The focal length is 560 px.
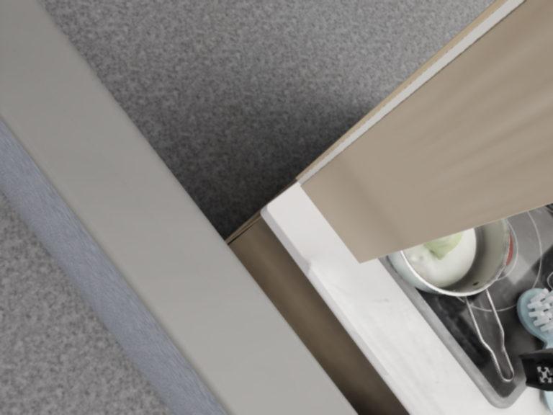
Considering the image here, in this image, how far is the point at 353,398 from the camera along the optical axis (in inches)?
25.71

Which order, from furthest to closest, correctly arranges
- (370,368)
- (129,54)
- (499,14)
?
(129,54)
(370,368)
(499,14)

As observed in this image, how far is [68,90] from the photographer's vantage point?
0.242 m

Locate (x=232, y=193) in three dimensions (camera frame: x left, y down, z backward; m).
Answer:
(0.084, -0.027, -1.083)

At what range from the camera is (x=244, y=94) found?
114.0 cm

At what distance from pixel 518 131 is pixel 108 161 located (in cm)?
17.2

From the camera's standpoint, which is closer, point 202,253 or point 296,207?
point 202,253

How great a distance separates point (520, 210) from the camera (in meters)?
0.256

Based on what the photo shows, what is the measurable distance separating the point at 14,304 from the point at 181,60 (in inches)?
21.60

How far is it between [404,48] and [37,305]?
936mm

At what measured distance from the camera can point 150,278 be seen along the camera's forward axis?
233mm

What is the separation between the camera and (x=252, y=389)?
23.4 cm

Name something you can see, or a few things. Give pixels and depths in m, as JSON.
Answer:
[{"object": "silver metal pot", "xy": [471, 254], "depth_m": 0.446}]

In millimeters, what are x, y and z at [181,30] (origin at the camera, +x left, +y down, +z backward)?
(191, -357, -1133)

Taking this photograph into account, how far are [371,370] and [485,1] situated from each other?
3.788ft

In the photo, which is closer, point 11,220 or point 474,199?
point 474,199

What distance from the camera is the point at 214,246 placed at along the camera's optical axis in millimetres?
244

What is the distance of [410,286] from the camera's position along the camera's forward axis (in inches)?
16.74
